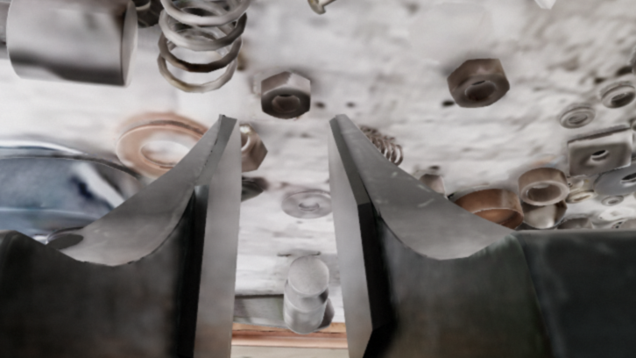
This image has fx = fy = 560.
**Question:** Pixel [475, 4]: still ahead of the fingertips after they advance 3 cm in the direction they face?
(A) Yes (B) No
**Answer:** (B) No

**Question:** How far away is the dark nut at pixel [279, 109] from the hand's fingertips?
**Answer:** 1.1 cm

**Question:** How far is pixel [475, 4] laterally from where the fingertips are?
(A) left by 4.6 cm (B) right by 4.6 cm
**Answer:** (B) right by 4.6 cm

